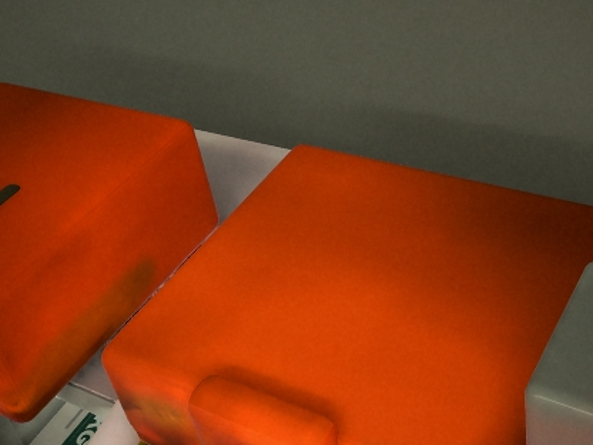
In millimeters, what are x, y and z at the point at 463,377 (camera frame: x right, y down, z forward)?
(125, 115, 661)

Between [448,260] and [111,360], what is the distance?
0.971 ft

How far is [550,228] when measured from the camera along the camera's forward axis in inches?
30.26

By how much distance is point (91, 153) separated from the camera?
93.5cm

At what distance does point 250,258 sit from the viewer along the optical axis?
0.81m

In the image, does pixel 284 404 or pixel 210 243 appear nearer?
pixel 284 404

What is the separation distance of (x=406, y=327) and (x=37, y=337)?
35.3cm

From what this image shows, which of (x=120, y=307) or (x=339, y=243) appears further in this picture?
(x=120, y=307)

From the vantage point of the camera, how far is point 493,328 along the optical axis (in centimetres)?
69.2

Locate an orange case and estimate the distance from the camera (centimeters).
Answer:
[63,224], 84.6 centimeters

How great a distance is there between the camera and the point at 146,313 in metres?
0.78

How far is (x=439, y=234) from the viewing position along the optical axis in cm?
78.8

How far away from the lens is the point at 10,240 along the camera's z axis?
839mm

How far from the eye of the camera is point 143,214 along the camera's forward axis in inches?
36.26

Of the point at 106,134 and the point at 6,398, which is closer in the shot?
the point at 6,398

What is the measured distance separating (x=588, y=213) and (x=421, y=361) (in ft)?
0.72

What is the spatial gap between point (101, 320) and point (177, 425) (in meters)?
0.20

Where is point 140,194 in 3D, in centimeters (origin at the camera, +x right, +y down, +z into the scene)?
(-15.9, -2.8, 91.0)
